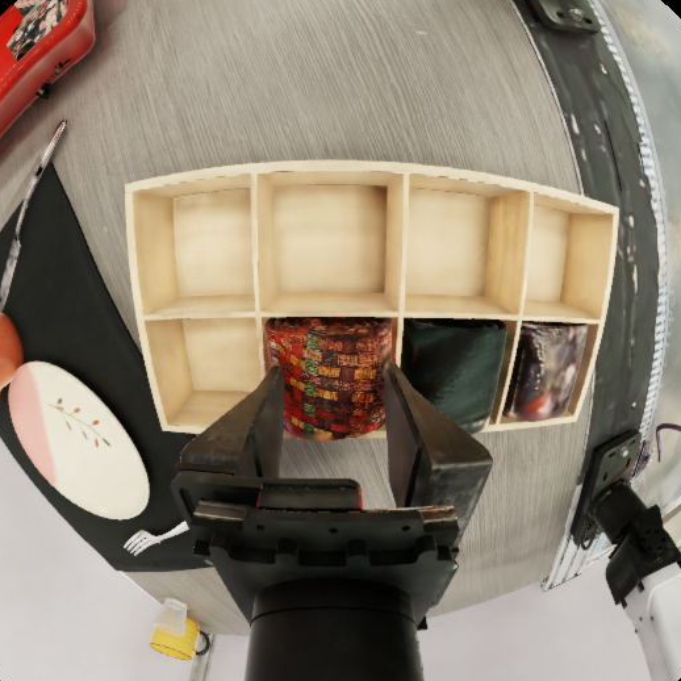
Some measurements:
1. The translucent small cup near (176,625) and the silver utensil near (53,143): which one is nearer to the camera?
The silver utensil, I think.
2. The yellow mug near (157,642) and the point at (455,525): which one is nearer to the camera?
The point at (455,525), I think.
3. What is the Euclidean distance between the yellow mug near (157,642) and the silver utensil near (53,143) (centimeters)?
Around 73.5 centimeters, point to point.
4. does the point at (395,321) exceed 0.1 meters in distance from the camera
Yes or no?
yes
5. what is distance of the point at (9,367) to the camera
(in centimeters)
Estimated at 20.6 centimeters.
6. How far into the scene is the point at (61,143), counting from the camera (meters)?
About 0.172 meters from the camera.
